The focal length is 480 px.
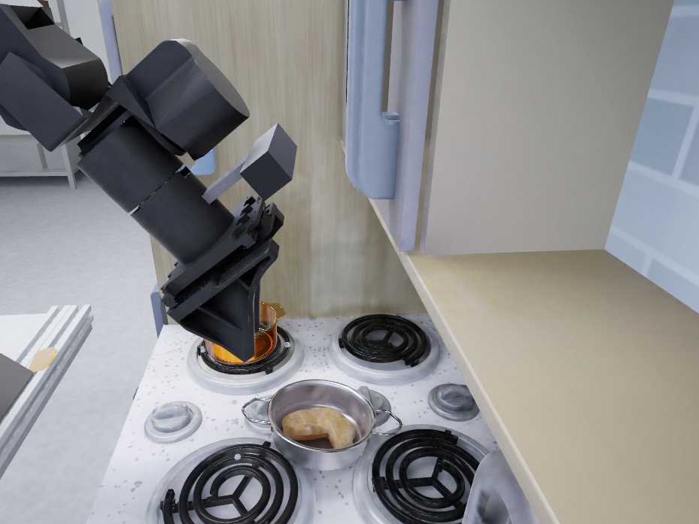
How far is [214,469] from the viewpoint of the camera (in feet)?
1.326

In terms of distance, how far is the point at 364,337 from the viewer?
1.911 ft

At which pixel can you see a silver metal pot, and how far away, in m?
(318, 389), 0.484 m

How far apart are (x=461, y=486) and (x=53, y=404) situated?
1.327m

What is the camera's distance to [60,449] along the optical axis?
1196 mm

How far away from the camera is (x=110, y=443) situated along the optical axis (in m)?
1.215

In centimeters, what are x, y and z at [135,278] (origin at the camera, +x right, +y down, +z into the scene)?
(-89.2, 6.9, 200.4)

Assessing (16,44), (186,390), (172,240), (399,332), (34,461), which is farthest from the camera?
(34,461)

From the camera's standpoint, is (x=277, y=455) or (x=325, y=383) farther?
(x=325, y=383)

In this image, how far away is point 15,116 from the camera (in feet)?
0.997

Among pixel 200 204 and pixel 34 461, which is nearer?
pixel 200 204

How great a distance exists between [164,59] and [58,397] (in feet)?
4.460

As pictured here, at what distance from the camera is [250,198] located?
0.410 m

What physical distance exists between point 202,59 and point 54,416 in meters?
1.308

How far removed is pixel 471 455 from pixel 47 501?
1070 millimetres

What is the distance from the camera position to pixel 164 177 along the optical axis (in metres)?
0.347

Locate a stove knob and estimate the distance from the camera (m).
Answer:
(179, 411), 0.464 m

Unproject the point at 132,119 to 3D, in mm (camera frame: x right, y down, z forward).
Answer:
(-153, -100, 340)

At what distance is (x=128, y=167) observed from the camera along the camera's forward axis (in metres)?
0.335
